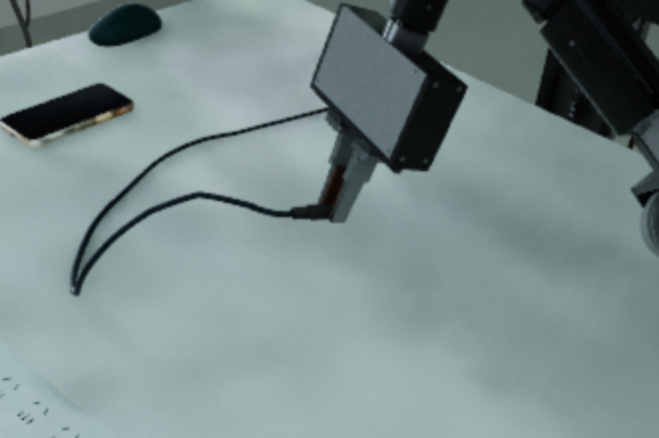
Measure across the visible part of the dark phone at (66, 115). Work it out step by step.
Actual size ≈ 15.1 cm
Edges: (11, 135), (123, 95)
Size in the image = √((123 − 11)² + (135 − 95)²) = 119 px
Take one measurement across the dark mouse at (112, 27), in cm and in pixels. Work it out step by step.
Actual size ≈ 11.0 cm
Edges: (88, 37), (156, 12)
Size in the image = √((156 − 88)² + (37 − 12)²) = 72 px
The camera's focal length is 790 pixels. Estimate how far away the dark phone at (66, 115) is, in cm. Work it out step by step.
Depth = focal length × actual size ÷ size in the image = 790 × 15.1 ÷ 119 = 100.2 cm
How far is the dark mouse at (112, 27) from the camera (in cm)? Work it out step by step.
Depth = focal length × actual size ÷ size in the image = 790 × 11.0 ÷ 72 = 120.7 cm
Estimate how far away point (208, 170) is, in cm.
97.9
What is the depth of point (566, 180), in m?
1.069
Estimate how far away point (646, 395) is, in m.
0.793
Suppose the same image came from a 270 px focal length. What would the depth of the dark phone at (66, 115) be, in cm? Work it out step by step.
Depth = focal length × actual size ÷ size in the image = 270 × 15.1 ÷ 119 = 34.3 cm
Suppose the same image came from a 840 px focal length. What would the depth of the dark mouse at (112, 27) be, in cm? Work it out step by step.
Depth = focal length × actual size ÷ size in the image = 840 × 11.0 ÷ 72 = 128.3 cm
